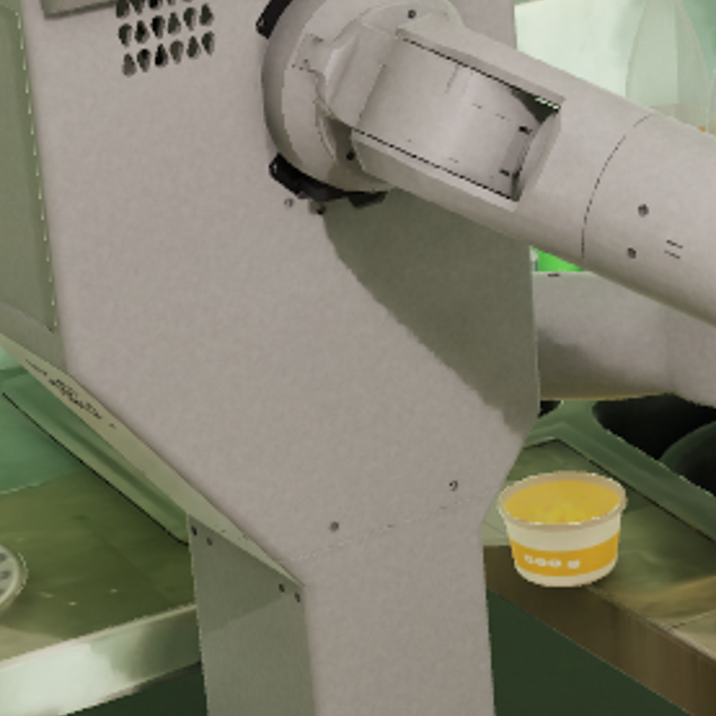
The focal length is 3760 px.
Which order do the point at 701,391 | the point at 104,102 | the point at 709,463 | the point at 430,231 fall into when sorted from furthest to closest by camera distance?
the point at 709,463 > the point at 701,391 > the point at 430,231 > the point at 104,102

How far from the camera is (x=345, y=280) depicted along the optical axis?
267.3 centimetres

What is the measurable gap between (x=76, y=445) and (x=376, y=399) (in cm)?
73.8

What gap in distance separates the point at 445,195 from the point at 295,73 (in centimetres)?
15.7

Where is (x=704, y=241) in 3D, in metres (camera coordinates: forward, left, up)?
(2.385, -0.220, 0.074)

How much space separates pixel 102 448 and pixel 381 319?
74.5 centimetres

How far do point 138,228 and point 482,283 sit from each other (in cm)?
29.7

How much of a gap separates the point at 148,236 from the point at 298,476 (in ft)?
0.765

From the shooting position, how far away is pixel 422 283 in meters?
2.711

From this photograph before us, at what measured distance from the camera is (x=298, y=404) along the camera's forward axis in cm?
268.2

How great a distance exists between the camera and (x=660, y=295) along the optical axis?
7.967 ft

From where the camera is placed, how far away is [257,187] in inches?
102.73

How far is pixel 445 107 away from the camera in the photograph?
2.472 meters

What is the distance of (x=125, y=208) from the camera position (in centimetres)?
255.6

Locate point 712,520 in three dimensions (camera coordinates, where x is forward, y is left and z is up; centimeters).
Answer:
(315.5, -29.8, -13.7)

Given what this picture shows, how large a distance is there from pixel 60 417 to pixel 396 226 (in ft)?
2.797

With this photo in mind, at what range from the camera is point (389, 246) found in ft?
8.809

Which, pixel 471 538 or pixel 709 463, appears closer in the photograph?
pixel 471 538

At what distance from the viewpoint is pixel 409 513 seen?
108.89 inches

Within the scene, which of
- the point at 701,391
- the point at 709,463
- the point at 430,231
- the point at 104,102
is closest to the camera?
the point at 104,102

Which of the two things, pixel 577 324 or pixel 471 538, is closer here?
pixel 471 538

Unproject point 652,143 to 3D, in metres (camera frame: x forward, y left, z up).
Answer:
(2.421, -0.190, 0.138)
